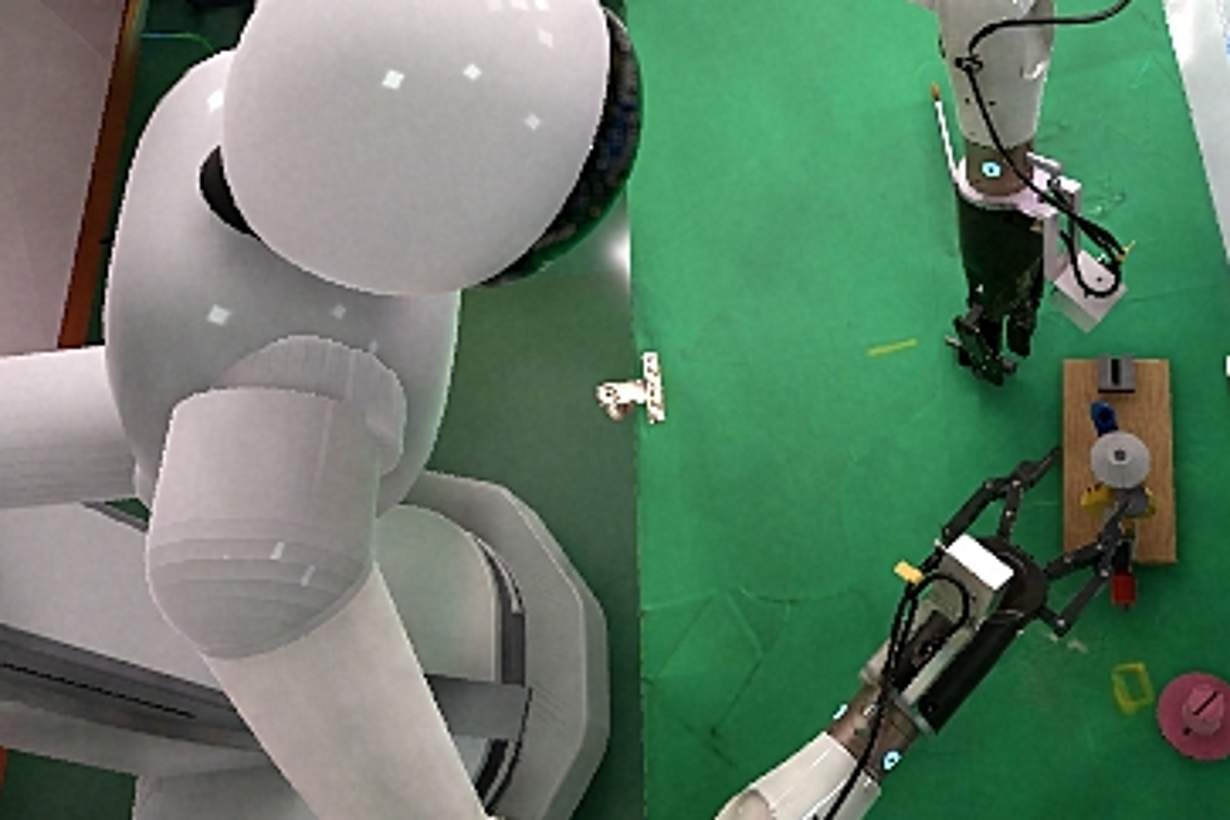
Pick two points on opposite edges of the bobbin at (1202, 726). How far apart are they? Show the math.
Physical size ≈ 6.9 cm
Edges: (1202, 675), (1202, 762)
Size in pixels = 762 - 675 = 87 px
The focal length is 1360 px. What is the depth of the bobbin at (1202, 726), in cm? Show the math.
Distance from the camera = focal length × physical size / size in pixels = 1360 × 6.9 / 87 = 107.9 cm
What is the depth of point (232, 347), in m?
0.782
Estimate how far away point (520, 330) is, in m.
2.392
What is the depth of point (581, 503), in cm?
222.8
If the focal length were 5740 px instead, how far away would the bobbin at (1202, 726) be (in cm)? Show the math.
Distance from the camera = focal length × physical size / size in pixels = 5740 × 6.9 / 87 = 455.2 cm
